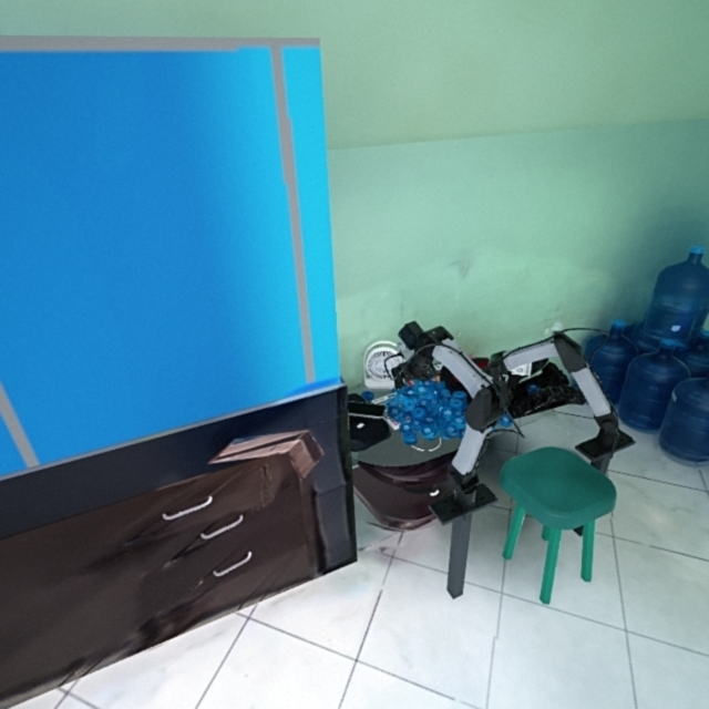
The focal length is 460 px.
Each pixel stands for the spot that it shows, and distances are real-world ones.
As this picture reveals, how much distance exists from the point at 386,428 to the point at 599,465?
0.795 meters

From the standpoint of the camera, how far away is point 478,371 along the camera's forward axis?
1204mm

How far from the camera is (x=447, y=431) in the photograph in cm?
171.2

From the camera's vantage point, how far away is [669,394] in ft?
7.325

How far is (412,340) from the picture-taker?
1.362 metres

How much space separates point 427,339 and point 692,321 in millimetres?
1808

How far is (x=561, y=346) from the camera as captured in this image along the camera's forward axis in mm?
1496

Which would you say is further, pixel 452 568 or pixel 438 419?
pixel 438 419

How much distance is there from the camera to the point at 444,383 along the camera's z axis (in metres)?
1.959

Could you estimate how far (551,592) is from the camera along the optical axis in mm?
1594

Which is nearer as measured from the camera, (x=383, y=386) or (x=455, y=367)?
(x=455, y=367)

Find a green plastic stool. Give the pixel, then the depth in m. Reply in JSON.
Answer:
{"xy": [574, 484], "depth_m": 1.517}

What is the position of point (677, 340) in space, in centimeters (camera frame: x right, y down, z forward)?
(166.5, -7.1, 235.1)

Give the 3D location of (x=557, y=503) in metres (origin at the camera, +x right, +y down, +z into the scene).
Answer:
(0.645, 0.473, 1.447)

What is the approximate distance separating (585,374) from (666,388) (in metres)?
1.016

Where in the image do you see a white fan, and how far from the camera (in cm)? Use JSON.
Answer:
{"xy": [377, 356], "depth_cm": 193.2}

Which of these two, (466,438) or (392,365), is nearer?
(466,438)

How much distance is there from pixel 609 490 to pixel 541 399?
1.390 ft

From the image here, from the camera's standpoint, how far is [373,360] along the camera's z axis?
196.2cm
